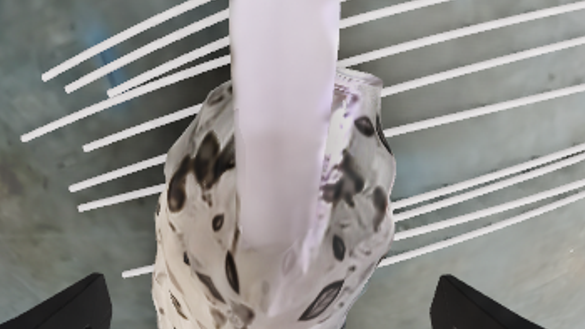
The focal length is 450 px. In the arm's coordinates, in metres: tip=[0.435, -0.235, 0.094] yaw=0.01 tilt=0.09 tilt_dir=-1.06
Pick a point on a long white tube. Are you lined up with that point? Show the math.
Long white tube: at (351, 19)
Where the gripper would land: (269, 287)
Offset right in the picture ≈ 0.024 m
Offset up in the picture ≈ 0.061 m
Picture right, in the arm's axes = (cos(yaw), sin(yaw)) = (cos(0.01), sin(0.01)) = (1.000, 0.010)
Picture up, in the arm's axes = (-sin(yaw), cos(yaw)) = (-0.010, 1.000)
Move = offset right * picture right + offset up * picture up = 0.024 * (1.000, 0.010) + 0.061 * (-0.010, 1.000) = (0.023, 0.061) m
New position = tip + move = (0.435, -0.235) + (0.023, 0.061) = (0.458, -0.174) m
Length of the move = sqrt(0.023^2 + 0.061^2) = 0.065 m
Lined up (within 0.02 m)? 0.065 >= 0.02, so no
